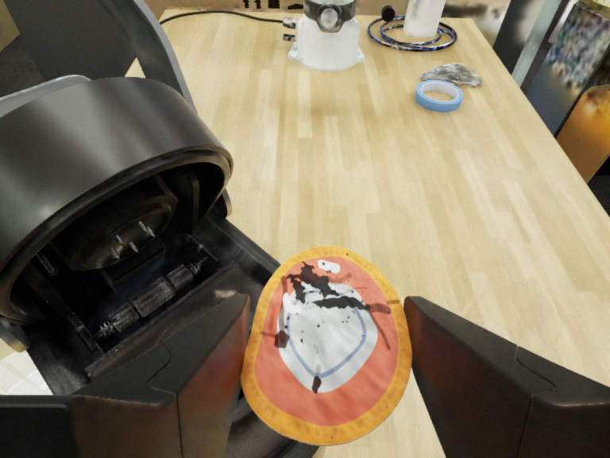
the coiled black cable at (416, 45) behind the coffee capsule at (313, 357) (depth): 90 cm.
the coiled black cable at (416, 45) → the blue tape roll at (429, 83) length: 20 cm.
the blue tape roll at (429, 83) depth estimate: 86 cm.
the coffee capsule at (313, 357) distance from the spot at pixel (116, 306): 17 cm.
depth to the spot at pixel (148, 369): 6 cm.
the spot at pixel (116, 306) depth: 23 cm.
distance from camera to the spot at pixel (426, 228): 61 cm.
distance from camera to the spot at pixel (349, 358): 10 cm.
